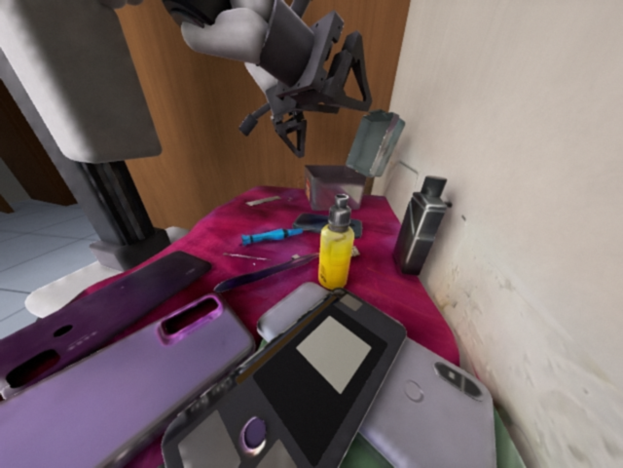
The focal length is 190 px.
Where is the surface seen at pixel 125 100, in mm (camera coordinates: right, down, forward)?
(-417, -298, 416)

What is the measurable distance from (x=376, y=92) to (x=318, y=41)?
54.6 cm

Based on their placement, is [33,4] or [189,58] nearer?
[33,4]

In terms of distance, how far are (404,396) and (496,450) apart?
5.1cm

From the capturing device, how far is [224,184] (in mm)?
848

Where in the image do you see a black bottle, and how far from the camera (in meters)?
(421, 213), 0.206 meters

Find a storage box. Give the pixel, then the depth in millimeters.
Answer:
(373,133), 450 millimeters

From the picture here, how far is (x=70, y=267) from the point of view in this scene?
34.79 inches

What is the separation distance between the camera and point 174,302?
0.19 m

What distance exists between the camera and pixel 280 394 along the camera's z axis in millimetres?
107

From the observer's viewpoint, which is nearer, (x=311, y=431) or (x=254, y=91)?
(x=311, y=431)

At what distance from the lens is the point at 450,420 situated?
0.11 meters

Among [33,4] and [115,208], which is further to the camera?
[115,208]

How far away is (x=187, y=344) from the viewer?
0.479 feet

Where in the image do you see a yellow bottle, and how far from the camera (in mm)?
[330, 269], 197 mm

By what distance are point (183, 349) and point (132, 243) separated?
63.5cm

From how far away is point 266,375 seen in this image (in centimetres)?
11.6

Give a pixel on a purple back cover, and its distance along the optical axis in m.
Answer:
(121, 307), 0.178 m

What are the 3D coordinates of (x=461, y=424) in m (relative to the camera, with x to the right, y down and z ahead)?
(0.085, 0.108, 0.105)

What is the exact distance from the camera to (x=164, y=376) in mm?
127

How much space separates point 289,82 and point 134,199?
0.62 metres
